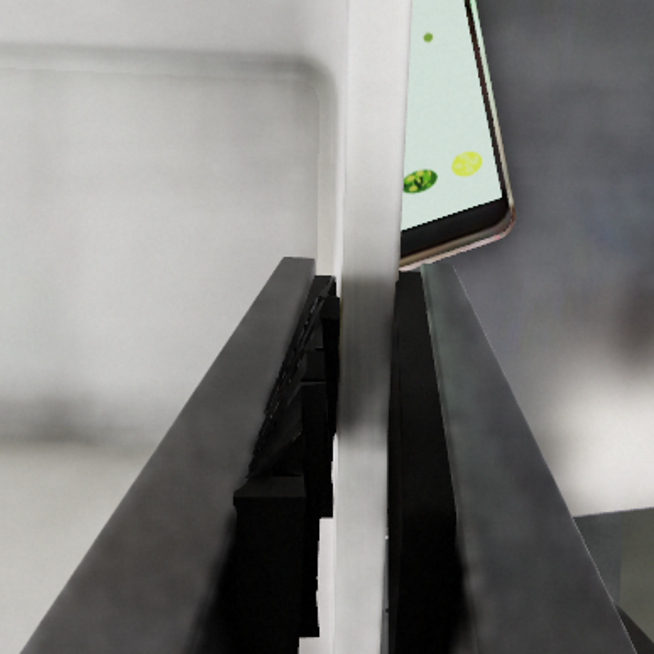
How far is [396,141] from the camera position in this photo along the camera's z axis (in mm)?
75

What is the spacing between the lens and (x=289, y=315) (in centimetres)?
6.7

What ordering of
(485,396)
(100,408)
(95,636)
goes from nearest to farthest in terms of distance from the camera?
(95,636) → (485,396) → (100,408)

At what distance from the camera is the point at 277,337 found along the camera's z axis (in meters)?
0.062

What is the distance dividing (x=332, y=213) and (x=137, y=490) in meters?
0.106

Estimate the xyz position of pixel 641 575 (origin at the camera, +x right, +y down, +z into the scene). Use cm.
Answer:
(69.5, 54.9, 150.3)

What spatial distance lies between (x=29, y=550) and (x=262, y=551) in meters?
0.102

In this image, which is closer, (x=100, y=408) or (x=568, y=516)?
(x=568, y=516)

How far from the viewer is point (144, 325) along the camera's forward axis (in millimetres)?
154

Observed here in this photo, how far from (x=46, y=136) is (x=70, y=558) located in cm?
8.0

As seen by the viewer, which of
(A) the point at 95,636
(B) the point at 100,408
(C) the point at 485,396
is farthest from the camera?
(B) the point at 100,408

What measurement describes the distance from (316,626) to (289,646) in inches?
0.44

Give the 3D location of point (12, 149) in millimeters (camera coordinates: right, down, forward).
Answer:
(-61, -34, 147)

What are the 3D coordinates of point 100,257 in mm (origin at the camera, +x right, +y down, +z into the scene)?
(-46, -14, 151)

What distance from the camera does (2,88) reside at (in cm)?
14.5

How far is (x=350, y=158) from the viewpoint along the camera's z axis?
7.6cm

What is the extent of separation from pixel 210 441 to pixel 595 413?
334mm

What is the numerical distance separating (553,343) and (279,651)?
306mm

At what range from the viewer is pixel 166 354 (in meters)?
0.155

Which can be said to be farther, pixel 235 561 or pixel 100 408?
pixel 100 408

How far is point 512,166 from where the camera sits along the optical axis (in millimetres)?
303

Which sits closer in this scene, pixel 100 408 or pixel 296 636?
pixel 296 636

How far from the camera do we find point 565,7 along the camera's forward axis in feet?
0.952
